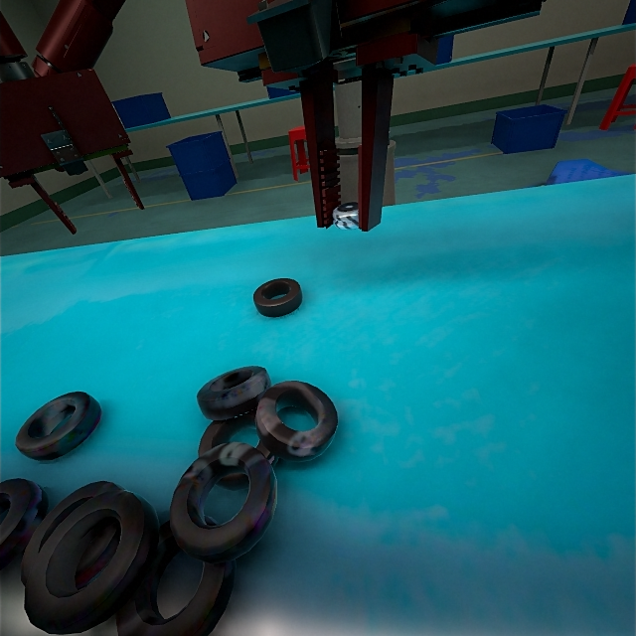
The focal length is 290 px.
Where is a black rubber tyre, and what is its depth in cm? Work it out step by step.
Location: (285, 303)
Endpoints: (255, 305), (302, 289)
Span in pixels = √((302 - 255)² + (305 - 289)²) = 50 px
Physical span ≈ 3.5 cm
Depth = focal length · physical span / span in pixels = 290 · 3.5 / 50 = 20.3 cm
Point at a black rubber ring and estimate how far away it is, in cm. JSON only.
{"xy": [89, 411], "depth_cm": 15.5}
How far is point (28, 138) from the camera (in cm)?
35.7
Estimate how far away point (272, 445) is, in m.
0.11
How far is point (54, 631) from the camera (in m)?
0.08
